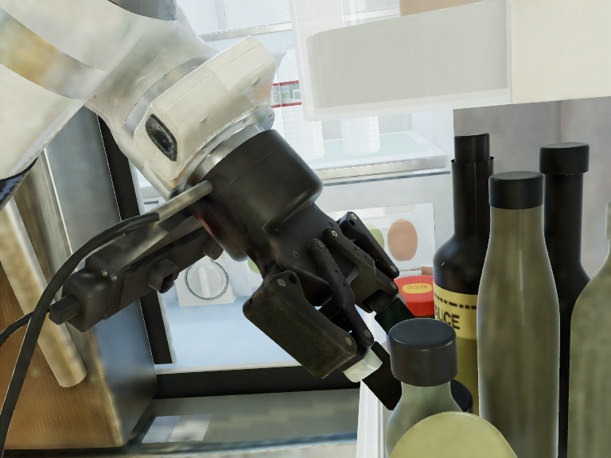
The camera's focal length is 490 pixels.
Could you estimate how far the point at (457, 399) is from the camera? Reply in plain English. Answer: The photo places the point at (457, 399) at a depth of 29 centimeters.
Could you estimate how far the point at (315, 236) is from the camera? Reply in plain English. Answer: The photo places the point at (315, 236) at a depth of 31 centimeters.
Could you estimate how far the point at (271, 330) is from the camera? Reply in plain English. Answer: The photo places the point at (271, 330) at a depth of 25 centimeters.
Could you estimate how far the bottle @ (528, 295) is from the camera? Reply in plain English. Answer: The photo places the bottle @ (528, 295) at a depth of 28 centimeters.
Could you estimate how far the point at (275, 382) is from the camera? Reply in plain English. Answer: The photo places the point at (275, 382) at a depth of 63 centimeters.
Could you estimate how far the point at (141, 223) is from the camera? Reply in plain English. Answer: The photo places the point at (141, 223) at a depth of 23 centimeters.
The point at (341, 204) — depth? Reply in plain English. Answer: The photo places the point at (341, 204) at a depth of 76 centimeters.
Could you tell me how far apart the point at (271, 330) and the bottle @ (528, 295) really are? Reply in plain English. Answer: Straight-line distance, the point at (271, 330) to the bottle @ (528, 295): 15 centimeters.
